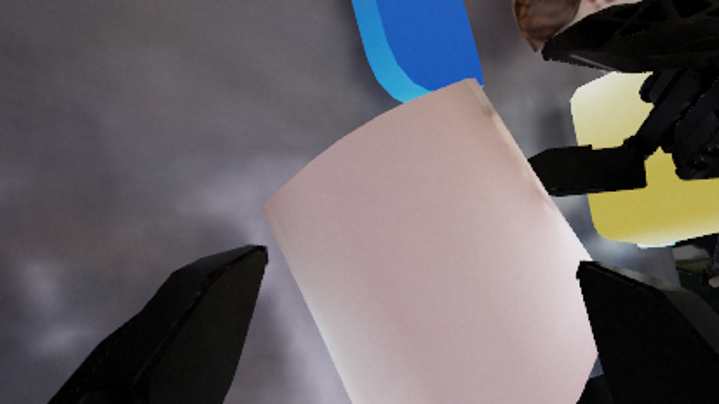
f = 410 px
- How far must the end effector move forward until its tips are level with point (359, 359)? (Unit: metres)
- It's 0.021m.
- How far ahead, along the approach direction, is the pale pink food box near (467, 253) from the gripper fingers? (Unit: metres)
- Around 0.018m forward.
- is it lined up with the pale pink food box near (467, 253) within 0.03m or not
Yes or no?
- yes
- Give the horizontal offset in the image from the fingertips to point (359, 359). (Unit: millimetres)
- I'd say 23mm left.
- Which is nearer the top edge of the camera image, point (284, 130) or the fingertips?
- Point (284, 130) is nearer the top of the camera image than the fingertips.
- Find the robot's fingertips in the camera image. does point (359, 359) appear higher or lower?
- In the camera image, point (359, 359) appears lower than the robot's fingertips.
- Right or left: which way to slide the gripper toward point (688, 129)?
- Right, I think.
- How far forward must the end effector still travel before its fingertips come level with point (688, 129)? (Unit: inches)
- Point (688, 129): 4.0in.
